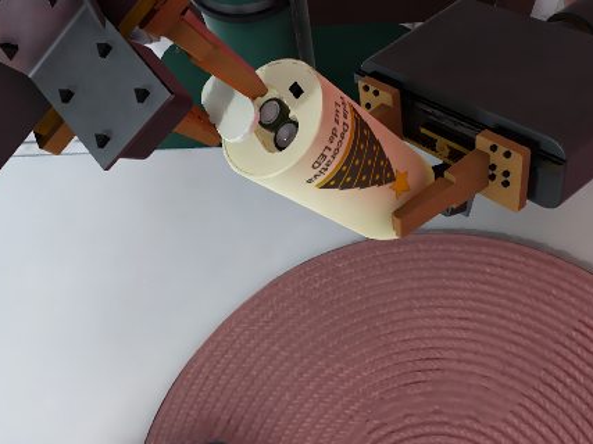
Looking at this photo, is the white battery cover at 224,106 or pixel 214,344 farther from where the picture was taken? Answer: pixel 214,344
I'd like the distance from the camera to the unlit cream candle at 363,188. (in centimeters) Answer: 28.1 centimetres
what is distance of pixel 454,237 to the camera
(in centimeters) Answer: 43.0 centimetres
Estimate the distance between the camera and pixel 243,88. (in centimeters) Answer: 23.5 centimetres
How far away from the viewer does pixel 303,396 sit? (in centimeters) Answer: 40.2 centimetres
